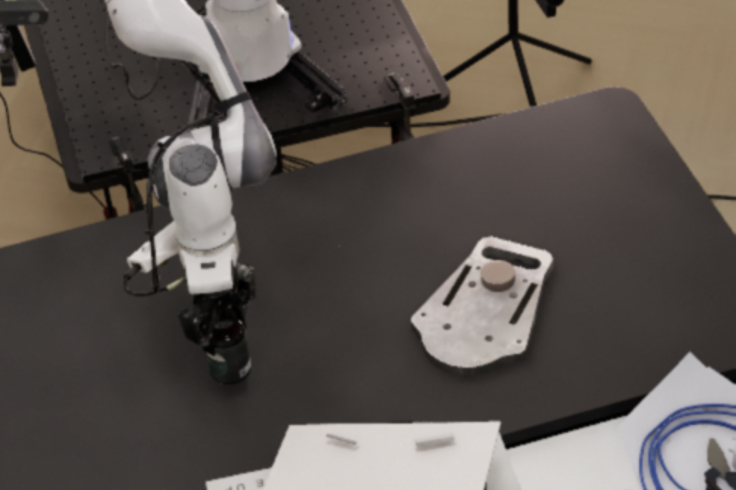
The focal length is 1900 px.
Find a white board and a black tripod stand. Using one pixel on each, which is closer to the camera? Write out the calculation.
White board: at (310, 469), depth: about 258.9 cm
Black tripod stand: at (513, 5), depth: about 420.1 cm
Comparison: 258.9 < 420.1
Answer: white board
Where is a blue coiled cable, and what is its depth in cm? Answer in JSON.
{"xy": [650, 465], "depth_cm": 277.2}
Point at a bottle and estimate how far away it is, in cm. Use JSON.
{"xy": [230, 350], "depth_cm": 285.1}
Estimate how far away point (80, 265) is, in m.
3.18
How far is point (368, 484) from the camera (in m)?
2.53
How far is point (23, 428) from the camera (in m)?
2.93
